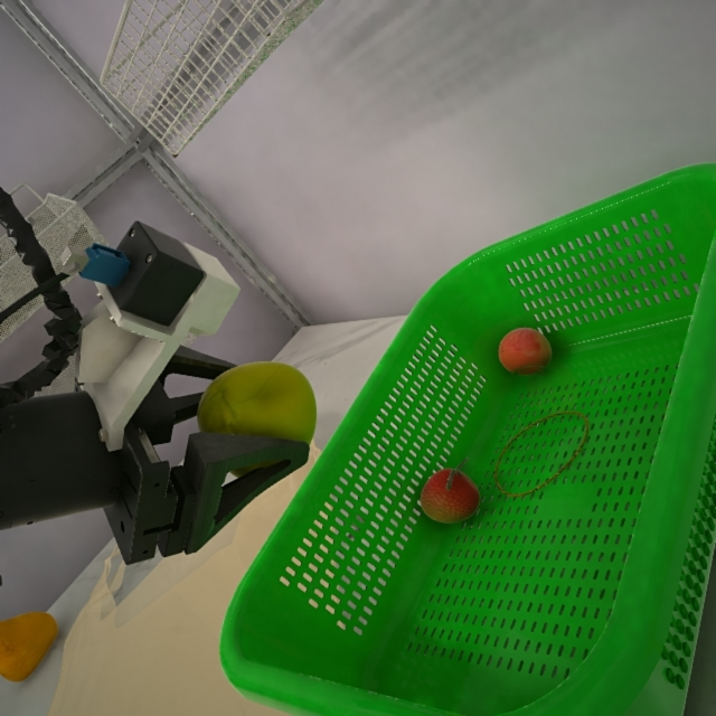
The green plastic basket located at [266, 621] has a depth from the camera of 40.5 cm.
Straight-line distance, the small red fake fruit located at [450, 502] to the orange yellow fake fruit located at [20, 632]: 62.5 cm.
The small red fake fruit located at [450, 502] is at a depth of 46.3 cm.
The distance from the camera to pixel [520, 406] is 54.2 cm.
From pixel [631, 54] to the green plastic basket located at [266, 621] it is 42.6 cm.
